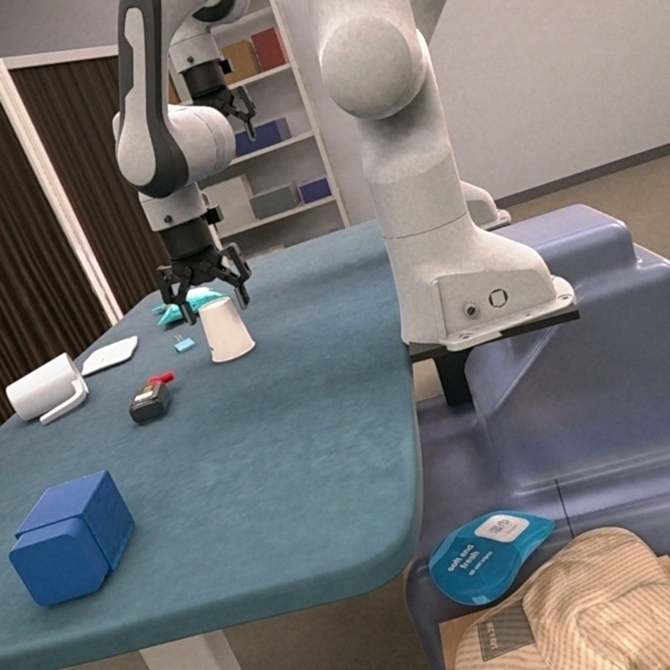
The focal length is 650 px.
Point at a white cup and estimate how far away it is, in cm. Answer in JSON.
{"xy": [53, 379], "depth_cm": 108.7}
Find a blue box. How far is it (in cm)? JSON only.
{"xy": [82, 534], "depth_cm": 55.6}
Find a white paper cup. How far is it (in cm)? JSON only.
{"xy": [223, 311], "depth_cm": 103.4}
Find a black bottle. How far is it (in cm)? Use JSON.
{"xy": [148, 403], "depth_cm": 90.0}
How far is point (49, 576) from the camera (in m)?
0.555
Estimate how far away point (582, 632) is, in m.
0.737
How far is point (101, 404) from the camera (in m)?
1.055
